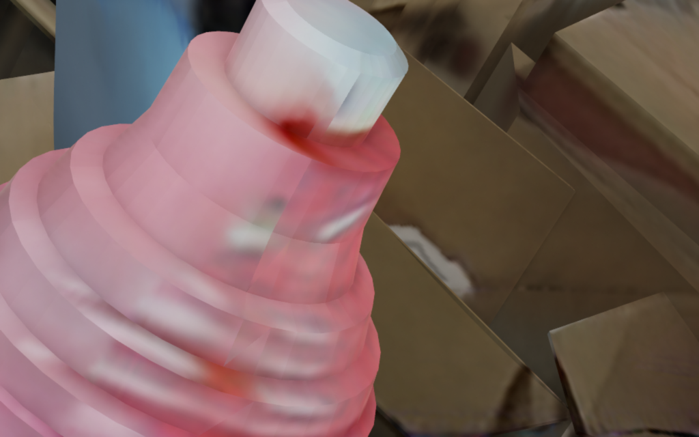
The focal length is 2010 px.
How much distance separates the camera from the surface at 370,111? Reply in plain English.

That's 59.7 centimetres.

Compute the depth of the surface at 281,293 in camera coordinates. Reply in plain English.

59.9 centimetres or so.

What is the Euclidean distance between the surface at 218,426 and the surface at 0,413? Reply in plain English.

Best guess: 6.4 centimetres.

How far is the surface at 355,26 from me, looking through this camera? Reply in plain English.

60.2 centimetres, roughly.

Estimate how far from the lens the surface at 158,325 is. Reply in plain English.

It's roughly 58.5 centimetres from the lens.

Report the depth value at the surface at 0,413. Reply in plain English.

The surface at 0,413 sits about 58.8 centimetres away.

